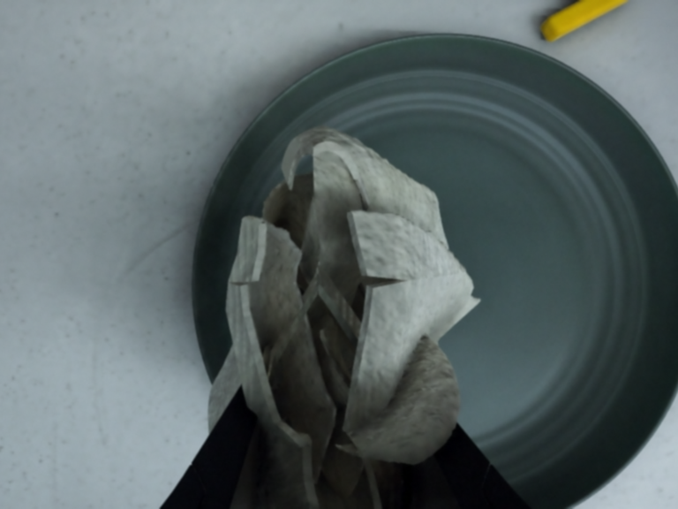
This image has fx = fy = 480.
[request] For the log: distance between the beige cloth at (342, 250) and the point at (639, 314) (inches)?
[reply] 8.7
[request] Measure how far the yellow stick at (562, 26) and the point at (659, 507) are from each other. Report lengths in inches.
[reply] 10.7
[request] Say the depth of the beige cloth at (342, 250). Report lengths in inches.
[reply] 4.6
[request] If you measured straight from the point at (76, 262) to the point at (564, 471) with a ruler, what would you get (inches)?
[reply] 11.3
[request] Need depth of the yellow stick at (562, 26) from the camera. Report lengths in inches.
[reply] 10.7
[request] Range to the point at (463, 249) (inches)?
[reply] 10.7
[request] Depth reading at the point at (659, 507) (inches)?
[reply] 11.1
